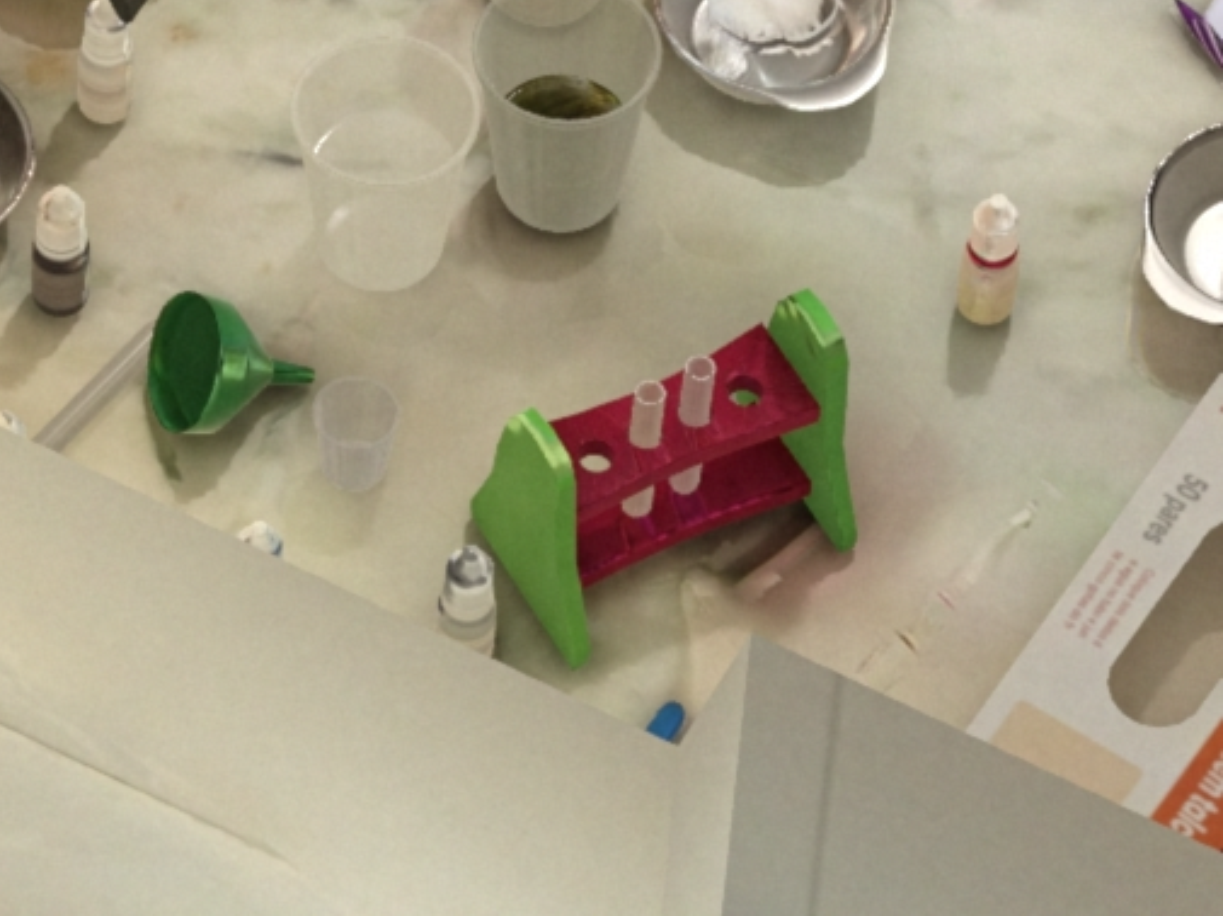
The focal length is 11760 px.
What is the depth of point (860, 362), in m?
4.399
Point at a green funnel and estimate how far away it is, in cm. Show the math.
Position in the image: (216, 352)
Edge pixels: (184, 291), (241, 406)
Span in pixels = √((241 − 184)² + (406 − 291)²) = 128 px
Physical span ≈ 5.0 cm
Distance = focal length × physical span ÷ span in pixels = 11760 × 5.0 ÷ 128 = 459.4 cm
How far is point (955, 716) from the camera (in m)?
4.304
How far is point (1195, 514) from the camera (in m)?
4.308
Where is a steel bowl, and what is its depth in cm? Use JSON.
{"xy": [795, 71], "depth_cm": 447.8}
